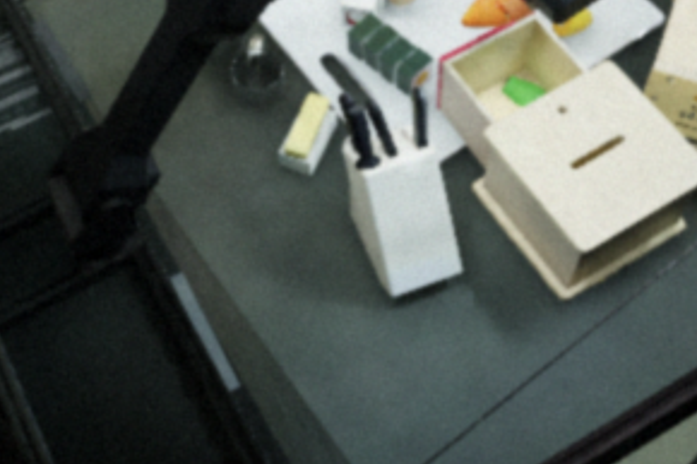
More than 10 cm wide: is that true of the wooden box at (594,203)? Yep
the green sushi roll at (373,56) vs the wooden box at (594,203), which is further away The green sushi roll
